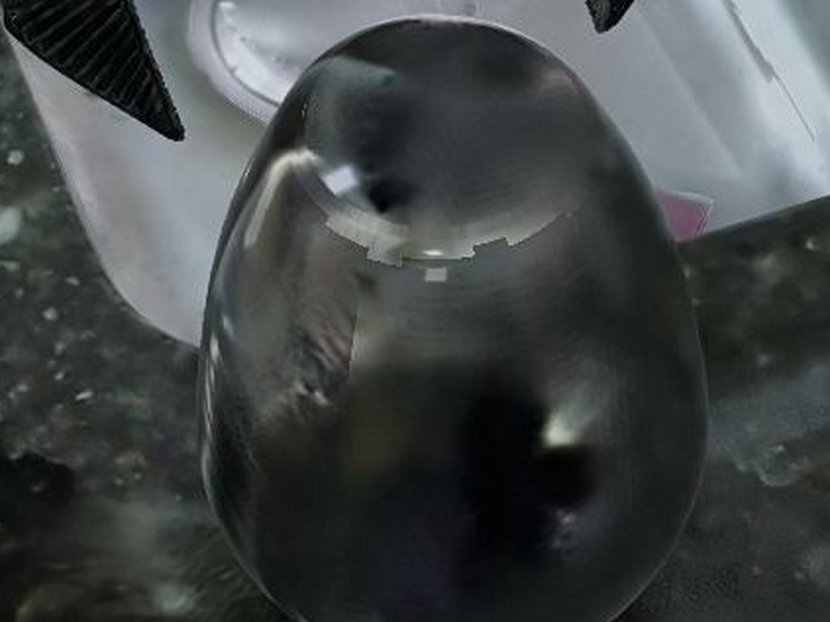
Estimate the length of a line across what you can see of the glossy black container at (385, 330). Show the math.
Physical size ≈ 12.8 cm
Edge pixels: (200, 351), (701, 351)
Size in the image = 701 - 200 = 501 px
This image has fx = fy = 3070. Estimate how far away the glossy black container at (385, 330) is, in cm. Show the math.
Distance from the camera = focal length · physical size / size in the image = 3070 · 12.8 / 501 = 78.4 cm
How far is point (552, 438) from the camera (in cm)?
75.2
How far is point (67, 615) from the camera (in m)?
0.885
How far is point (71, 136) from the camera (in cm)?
111.4
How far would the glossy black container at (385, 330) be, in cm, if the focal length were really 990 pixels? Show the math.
Distance from the camera = focal length · physical size / size in the image = 990 · 12.8 / 501 = 25.3 cm
